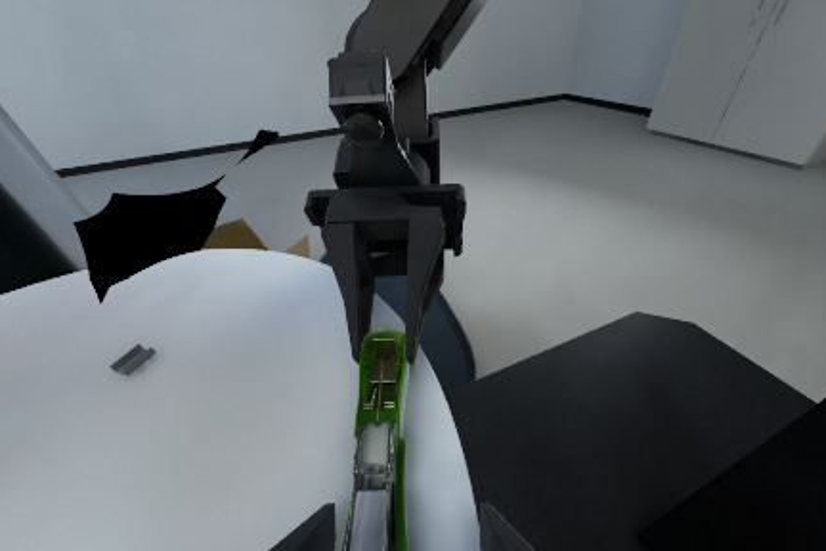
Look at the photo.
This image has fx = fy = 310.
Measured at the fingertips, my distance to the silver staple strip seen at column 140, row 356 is 211 millimeters.
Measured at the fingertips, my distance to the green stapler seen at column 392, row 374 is 77 millimeters.
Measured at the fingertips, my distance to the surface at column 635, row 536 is 375 millimeters.
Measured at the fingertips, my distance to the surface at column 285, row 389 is 116 millimeters.
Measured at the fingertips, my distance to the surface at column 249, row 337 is 173 millimeters.
